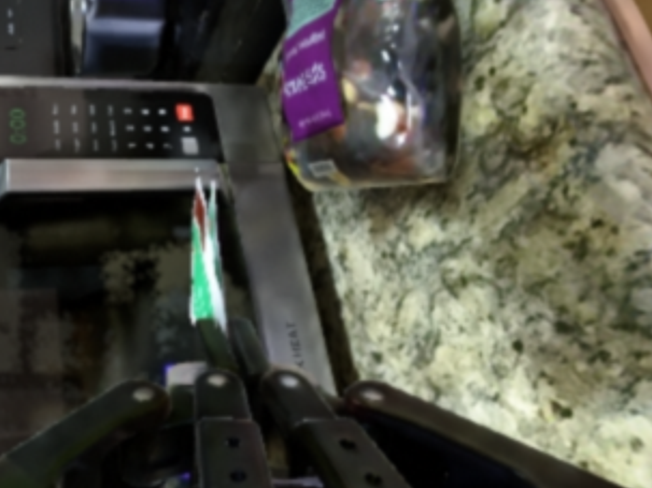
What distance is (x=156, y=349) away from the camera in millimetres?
311

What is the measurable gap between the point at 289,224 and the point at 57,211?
0.173 m

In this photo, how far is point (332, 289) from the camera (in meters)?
0.428

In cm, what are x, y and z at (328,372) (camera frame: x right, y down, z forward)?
(-0.6, 9.0, 36.7)

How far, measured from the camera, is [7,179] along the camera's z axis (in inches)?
10.74

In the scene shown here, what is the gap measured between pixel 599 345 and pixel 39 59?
74.4cm

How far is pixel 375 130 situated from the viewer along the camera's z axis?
1.016 ft

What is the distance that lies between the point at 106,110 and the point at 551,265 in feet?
0.957

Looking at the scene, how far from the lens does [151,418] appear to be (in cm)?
10.2

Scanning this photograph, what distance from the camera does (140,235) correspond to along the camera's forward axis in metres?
0.337

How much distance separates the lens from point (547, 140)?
0.926 ft

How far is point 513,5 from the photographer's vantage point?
0.972ft

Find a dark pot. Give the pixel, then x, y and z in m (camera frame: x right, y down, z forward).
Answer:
(108,33), at (-0.232, -0.224, 0.510)

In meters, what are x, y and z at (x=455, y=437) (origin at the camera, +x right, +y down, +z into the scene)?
(0.022, 0.040, 0.117)
